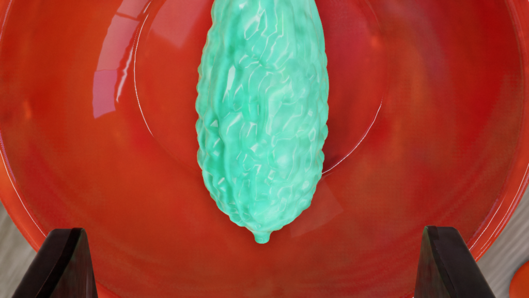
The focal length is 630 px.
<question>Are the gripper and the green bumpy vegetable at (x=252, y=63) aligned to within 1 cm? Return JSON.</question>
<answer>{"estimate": false}</answer>
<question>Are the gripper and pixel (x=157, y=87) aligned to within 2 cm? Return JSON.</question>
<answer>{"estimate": false}</answer>
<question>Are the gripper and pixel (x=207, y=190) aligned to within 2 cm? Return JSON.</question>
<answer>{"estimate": false}</answer>
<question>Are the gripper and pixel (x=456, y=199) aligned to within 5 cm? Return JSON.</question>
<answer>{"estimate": false}</answer>
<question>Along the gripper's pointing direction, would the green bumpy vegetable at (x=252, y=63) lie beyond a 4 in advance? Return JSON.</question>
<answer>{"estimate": false}</answer>
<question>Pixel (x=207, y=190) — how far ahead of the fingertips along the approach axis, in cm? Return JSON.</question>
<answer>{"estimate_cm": 10.0}</answer>
